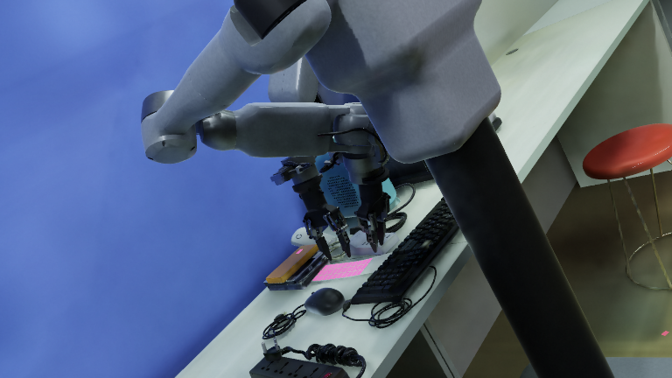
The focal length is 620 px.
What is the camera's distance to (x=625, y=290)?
2.10 m

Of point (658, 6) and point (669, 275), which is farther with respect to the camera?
point (658, 6)

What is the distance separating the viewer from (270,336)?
4.184 ft

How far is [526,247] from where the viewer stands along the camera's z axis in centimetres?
106.2

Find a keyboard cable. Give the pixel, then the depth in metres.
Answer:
[348, 301], 1.260 metres

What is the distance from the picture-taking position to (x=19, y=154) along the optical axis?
1255mm

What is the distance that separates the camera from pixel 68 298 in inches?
49.91

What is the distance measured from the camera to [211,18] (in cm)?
165.6

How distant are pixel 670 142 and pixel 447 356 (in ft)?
3.32

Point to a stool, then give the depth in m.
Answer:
[617, 153], 2.021 m

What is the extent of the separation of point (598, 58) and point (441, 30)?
46.73 inches

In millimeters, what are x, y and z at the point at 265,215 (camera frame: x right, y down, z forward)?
(-187, 71, 1656)

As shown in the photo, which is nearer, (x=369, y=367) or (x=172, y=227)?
(x=369, y=367)

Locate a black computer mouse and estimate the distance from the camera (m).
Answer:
[315, 304], 1.274 m

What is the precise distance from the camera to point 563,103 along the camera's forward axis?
1698 mm

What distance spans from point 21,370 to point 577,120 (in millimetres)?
2398

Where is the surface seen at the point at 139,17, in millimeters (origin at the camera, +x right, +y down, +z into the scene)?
(-475, -416, 1506)

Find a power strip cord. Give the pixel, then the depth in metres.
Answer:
(332, 356), 1.068 metres

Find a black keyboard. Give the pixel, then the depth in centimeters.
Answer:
[425, 247], 126.2 centimeters

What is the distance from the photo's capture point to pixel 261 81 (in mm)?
1734

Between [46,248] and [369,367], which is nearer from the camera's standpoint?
[369,367]

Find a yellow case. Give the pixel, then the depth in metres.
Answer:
[289, 264], 1.511 metres

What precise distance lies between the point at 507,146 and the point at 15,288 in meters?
1.19
